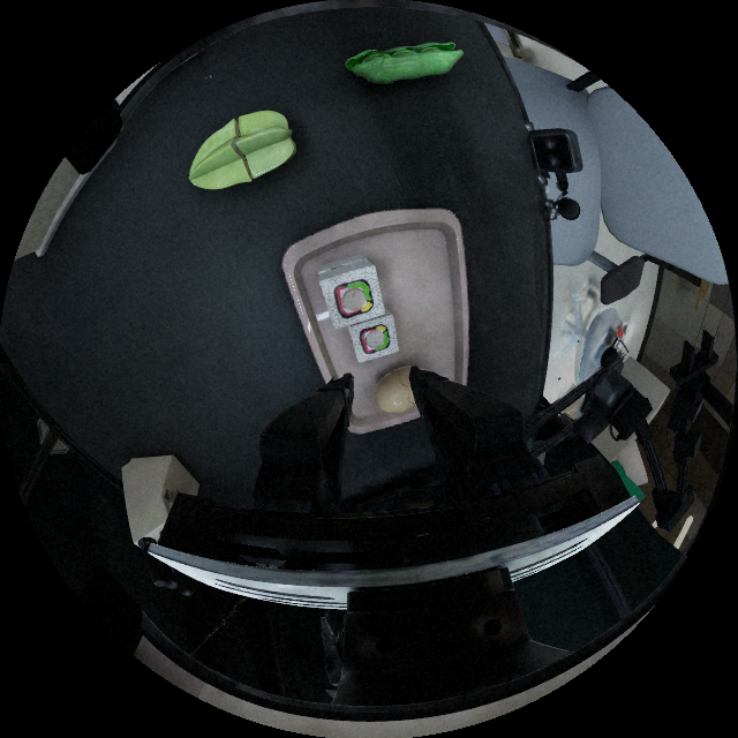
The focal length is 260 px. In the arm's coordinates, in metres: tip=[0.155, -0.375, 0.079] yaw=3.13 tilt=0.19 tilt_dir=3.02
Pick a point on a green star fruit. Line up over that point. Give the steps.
Green star fruit: at (264, 145)
Where the gripper would land: (358, 328)
Error right in the picture ≈ -0.053 m
Error up in the picture ≈ 0.142 m
Picture right, in the arm's axes = (cos(yaw), sin(yaw)) = (cos(3.13), sin(3.13)) = (-1.000, 0.012)
Picture up, in the arm's axes = (-sin(yaw), cos(yaw)) = (-0.012, -1.000)
Move = error right × picture right + error up × picture up = -0.053 × (-1.000, 0.012) + 0.142 × (-0.012, -1.000) = (0.051, -0.143) m
New position = tip + move = (0.155, -0.375) + (0.051, -0.143) = (0.206, -0.518) m
Distance to move = √(0.051² + (-0.143)²) = 0.152 m
Lined up to begin with (within 0.02 m)? 0.152 ≥ 0.02, so no
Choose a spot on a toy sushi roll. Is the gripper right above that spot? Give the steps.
Toy sushi roll: at (355, 299)
Where the gripper would land: (358, 328)
Error right in the picture ≈ -0.004 m
Error up in the picture ≈ 0.033 m
Picture right, in the arm's axes = (cos(yaw), sin(yaw)) = (cos(3.13), sin(3.13)) = (-1.000, 0.012)
Picture up, in the arm's axes = (-sin(yaw), cos(yaw)) = (-0.012, -1.000)
Move = error right × picture right + error up × picture up = -0.004 × (-1.000, 0.012) + 0.033 × (-0.012, -1.000) = (0.004, -0.033) m
New position = tip + move = (0.155, -0.375) + (0.004, -0.033) = (0.159, -0.408) m
Distance to move = √(0.004² + (-0.033)²) = 0.033 m
Lined up (within 0.02 m)? 0.033 ≥ 0.02, so no
